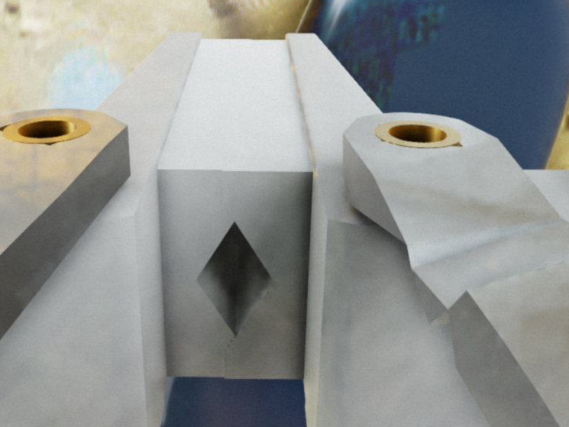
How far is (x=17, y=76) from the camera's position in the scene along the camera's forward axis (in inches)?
6.74

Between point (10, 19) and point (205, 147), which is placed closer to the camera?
point (205, 147)

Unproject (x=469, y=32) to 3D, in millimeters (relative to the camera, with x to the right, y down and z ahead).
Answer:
(37, -36, 144)

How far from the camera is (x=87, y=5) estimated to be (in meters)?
0.172

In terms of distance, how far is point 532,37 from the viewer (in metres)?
0.146

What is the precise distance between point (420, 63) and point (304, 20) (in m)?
0.027

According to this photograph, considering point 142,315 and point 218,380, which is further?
point 218,380

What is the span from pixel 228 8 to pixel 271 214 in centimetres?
12.4

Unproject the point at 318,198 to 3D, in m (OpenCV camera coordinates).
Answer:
(0.003, -0.001, 0.055)

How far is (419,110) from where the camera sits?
5.63 inches

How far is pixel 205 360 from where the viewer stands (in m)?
0.067

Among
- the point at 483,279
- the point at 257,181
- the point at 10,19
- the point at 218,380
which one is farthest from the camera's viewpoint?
the point at 10,19

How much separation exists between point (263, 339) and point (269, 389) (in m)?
0.078

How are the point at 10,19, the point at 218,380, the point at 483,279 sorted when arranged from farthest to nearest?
the point at 10,19
the point at 218,380
the point at 483,279

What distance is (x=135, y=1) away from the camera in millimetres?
173

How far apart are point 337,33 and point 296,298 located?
9.3 centimetres

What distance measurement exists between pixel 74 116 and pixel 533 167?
11.5 centimetres

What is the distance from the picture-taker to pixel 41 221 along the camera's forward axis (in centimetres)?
3.7

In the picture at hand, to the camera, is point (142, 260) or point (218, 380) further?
point (218, 380)

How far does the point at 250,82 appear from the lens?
8.6cm

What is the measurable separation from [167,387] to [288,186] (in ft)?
0.313

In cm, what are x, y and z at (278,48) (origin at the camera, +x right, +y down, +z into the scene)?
(-0.1, -2.4, 10.4)

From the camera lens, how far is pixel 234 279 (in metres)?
0.075
